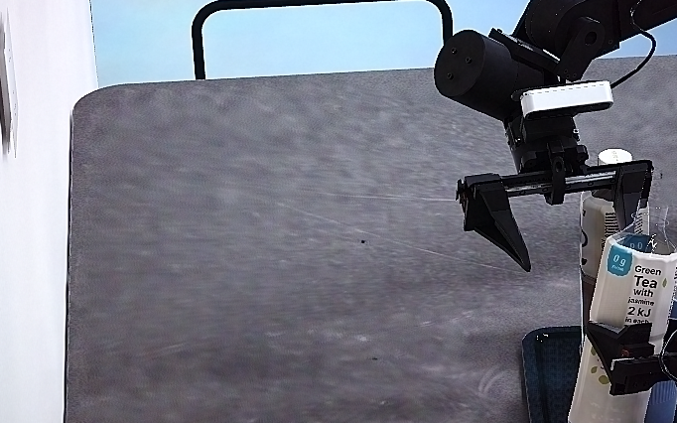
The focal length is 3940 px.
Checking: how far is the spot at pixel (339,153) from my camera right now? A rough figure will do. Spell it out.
thirteen feet
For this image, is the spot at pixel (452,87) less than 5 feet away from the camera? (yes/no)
no
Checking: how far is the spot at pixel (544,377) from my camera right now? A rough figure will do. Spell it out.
twelve feet
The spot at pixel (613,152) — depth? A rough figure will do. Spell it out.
eleven feet
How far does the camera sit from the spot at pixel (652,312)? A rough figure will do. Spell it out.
eleven feet
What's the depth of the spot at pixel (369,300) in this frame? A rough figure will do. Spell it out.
twelve feet
